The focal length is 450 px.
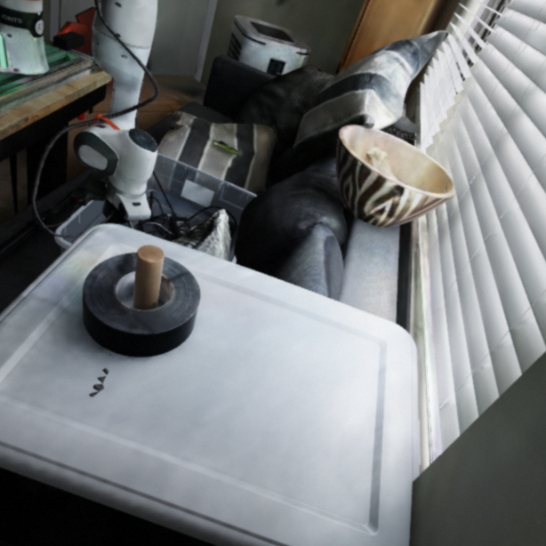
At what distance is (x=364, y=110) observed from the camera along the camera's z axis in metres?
1.18

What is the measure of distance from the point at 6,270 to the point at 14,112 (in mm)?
376

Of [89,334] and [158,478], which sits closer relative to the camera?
[158,478]

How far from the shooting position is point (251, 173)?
1.57 metres

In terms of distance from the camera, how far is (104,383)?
56.0 centimetres

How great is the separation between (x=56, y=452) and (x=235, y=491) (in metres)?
0.19

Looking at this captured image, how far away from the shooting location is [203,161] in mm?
1535

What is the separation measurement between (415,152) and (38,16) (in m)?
0.99

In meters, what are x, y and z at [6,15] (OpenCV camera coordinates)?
(-0.619, -0.598, 1.061)

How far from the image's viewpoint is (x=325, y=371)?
2.181ft

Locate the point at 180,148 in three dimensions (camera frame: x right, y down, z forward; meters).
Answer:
(-0.314, -0.419, 1.539)

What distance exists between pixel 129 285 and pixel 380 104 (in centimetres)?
90.5

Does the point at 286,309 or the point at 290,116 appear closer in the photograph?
the point at 286,309

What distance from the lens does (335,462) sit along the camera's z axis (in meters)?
0.56

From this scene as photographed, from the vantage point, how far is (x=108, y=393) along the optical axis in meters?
0.55

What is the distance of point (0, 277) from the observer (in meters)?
1.06

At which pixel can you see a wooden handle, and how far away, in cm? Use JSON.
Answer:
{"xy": [142, 298], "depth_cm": 61.2}

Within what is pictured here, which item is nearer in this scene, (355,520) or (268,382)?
(355,520)

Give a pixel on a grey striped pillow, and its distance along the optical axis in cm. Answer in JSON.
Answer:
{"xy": [389, 67], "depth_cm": 126.5}

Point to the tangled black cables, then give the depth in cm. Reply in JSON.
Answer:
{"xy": [181, 222], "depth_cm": 140.4}
